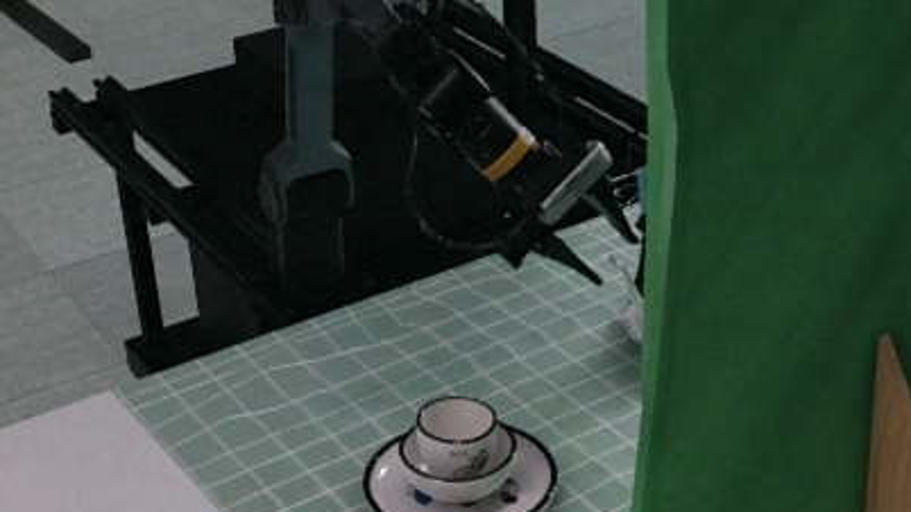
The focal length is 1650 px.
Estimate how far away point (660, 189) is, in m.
1.133
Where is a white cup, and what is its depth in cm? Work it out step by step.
Position in the image: (447, 429)
Edges: (416, 437), (496, 437)
Apparent size = 496 - 416 = 80 px
Actual size ≈ 7.4 cm
Distance = focal length × actual size / apparent size = 1650 × 7.4 / 80 = 152.6 cm
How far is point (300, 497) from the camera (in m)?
1.600
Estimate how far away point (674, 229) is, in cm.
109.9
